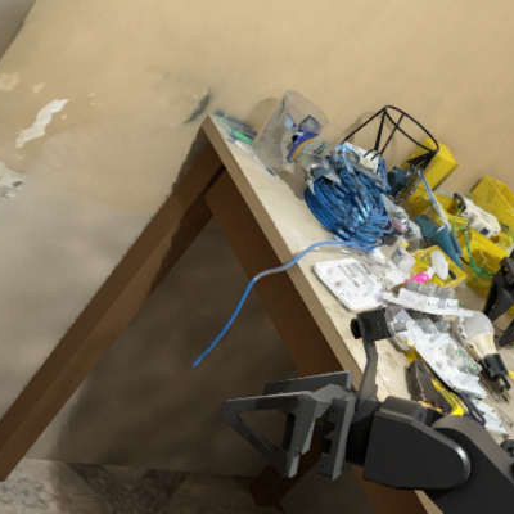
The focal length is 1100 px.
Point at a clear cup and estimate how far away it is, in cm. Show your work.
Pixel: (289, 124)
Opposite edges: (267, 166), (310, 101)
Apparent size = sqrt((310 - 267)^2 + (166 - 101)^2) = 78 px
True size ≈ 11.5 cm
Depth = focal length * true size / apparent size = 1100 * 11.5 / 78 = 162.2 cm
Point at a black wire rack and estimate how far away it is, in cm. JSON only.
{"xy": [423, 167], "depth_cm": 164.7}
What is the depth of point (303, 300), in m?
1.345
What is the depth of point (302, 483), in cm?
231.9
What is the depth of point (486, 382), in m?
1.432
